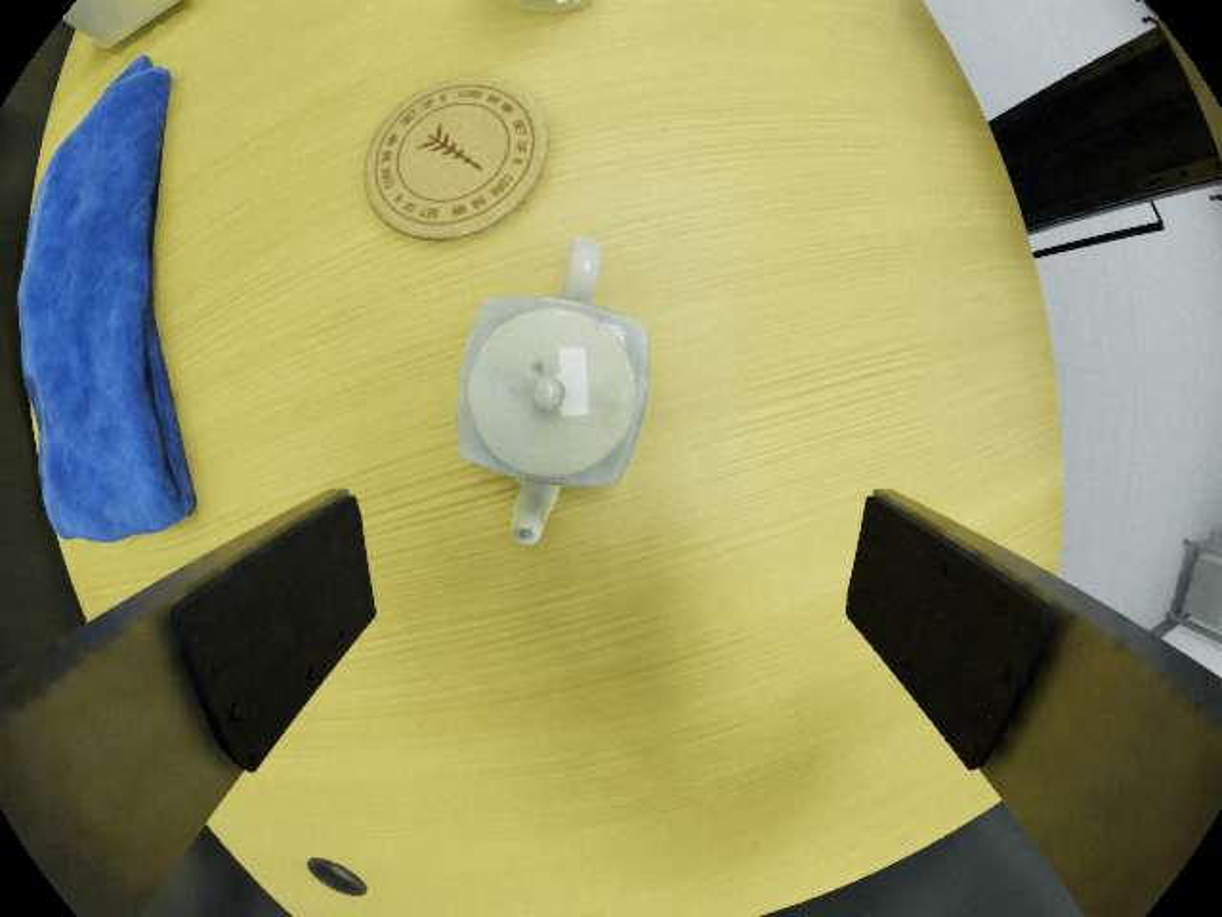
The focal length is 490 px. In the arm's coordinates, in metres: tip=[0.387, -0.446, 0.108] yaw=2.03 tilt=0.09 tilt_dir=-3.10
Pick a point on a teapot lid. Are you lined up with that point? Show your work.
Teapot lid: pixel (526, 384)
Spot straight below the gripper: (600, 475)
Gap right in the image ≈ -0.024 m
Gap up in the image ≈ 0.031 m
Image right, in the arm's axes = (cos(yaw), sin(yaw)) = (cos(2.03), sin(2.03)) = (-0.443, 0.896)
Image up, in the arm's axes = (-sin(yaw), cos(yaw)) = (-0.896, -0.443)
Move = gap right · image right + gap up · image up = -0.024 · (-0.443, 0.896) + 0.031 · (-0.896, -0.443) = (-0.017, -0.035) m
Target = tip + move = (0.387, -0.446) + (-0.017, -0.035) = (0.370, -0.481) m
Distance to move = √((-0.017)² + (-0.035)²) = 0.039 m
Lined up (within 0.02 m)? 0.039 ≥ 0.02, so no
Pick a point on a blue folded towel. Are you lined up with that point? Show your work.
Blue folded towel: pixel (96, 350)
Spot straight below the gripper: (600, 475)
Gap right in the image ≈ -0.327 m
Gap up in the image ≈ 0.072 m
Image right, in the arm's axes = (cos(yaw), sin(yaw)) = (cos(2.03), sin(2.03)) = (-0.443, 0.896)
Image up, in the arm's axes = (-sin(yaw), cos(yaw)) = (-0.896, -0.443)
Move = gap right · image right + gap up · image up = -0.327 · (-0.443, 0.896) + 0.072 · (-0.896, -0.443) = (0.080, -0.325) m
Target = tip + move = (0.387, -0.446) + (0.080, -0.325) = (0.467, -0.771) m
Distance to move = √(0.080² + (-0.325)²) = 0.335 m
Lined up (within 0.02 m)? 0.335 ≥ 0.02, so no
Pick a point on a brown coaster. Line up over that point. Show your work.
Brown coaster: pixel (485, 142)
Spot straight below the gripper: (600, 475)
Gap right in the image ≈ -0.057 m
Gap up in the image ≈ 0.156 m
Image right, in the arm's axes = (cos(yaw), sin(yaw)) = (cos(2.03), sin(2.03)) = (-0.443, 0.896)
Image up, in the arm's axes = (-sin(yaw), cos(yaw)) = (-0.896, -0.443)
Move = gap right · image right + gap up · image up = -0.057 · (-0.443, 0.896) + 0.156 · (-0.896, -0.443) = (-0.115, -0.120) m
Target = tip + move = (0.387, -0.446) + (-0.115, -0.120) = (0.272, -0.566) m
Distance to move = √((-0.115)² + (-0.120)²) = 0.166 m
Already lined up (within 0.02 m)? 0.166 ≥ 0.02, so no
